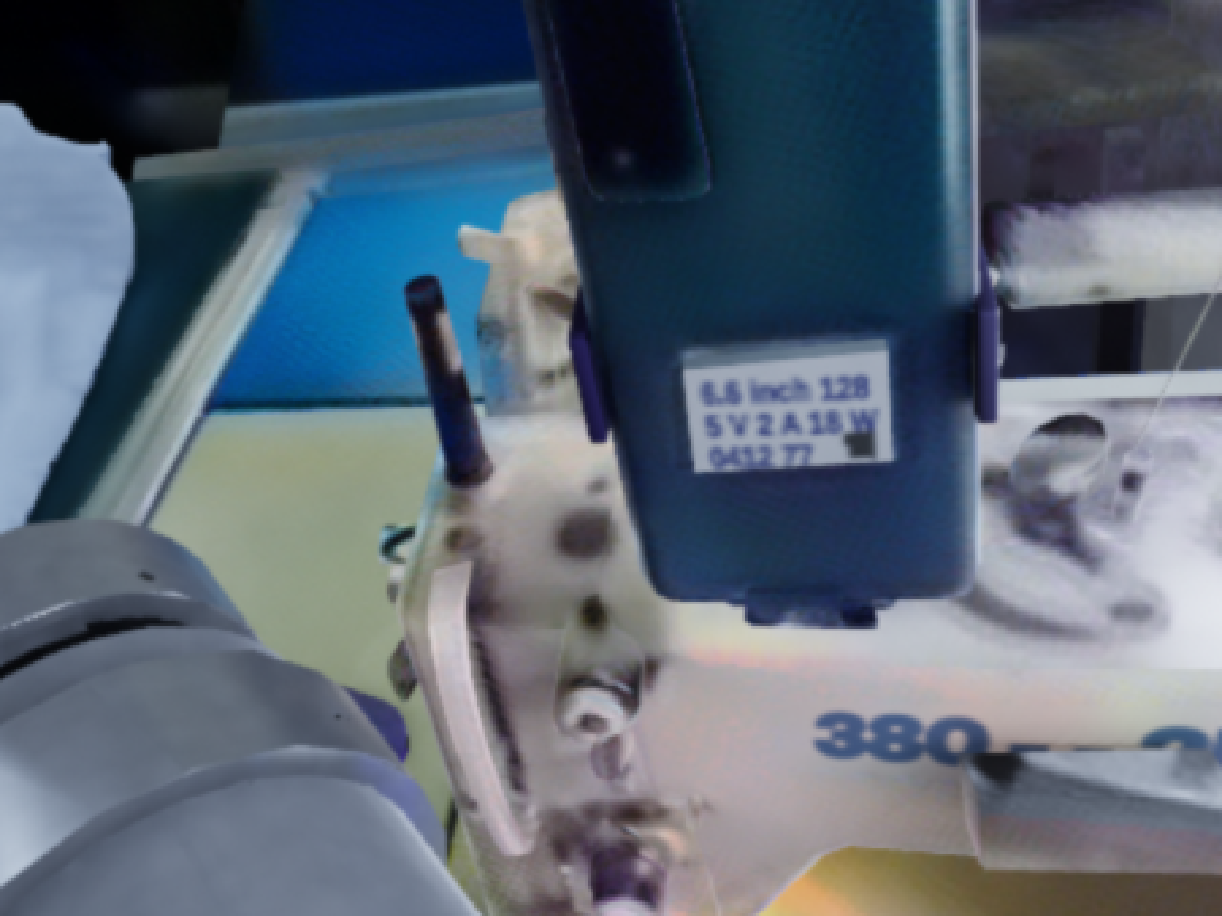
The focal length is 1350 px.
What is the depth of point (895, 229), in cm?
26.0
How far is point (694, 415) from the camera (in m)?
0.286
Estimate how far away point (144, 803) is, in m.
0.129
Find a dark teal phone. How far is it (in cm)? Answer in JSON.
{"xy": [770, 128], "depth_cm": 25.0}
